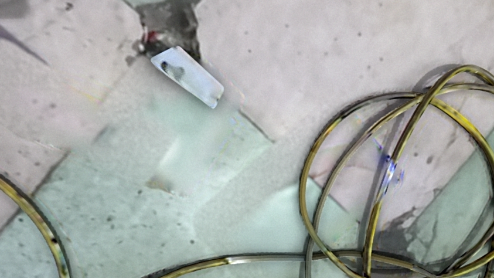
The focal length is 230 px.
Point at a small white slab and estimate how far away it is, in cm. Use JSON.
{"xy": [177, 64], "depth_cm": 16.0}
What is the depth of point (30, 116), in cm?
16.3
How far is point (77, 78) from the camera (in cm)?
16.5
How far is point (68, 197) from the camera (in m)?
0.177
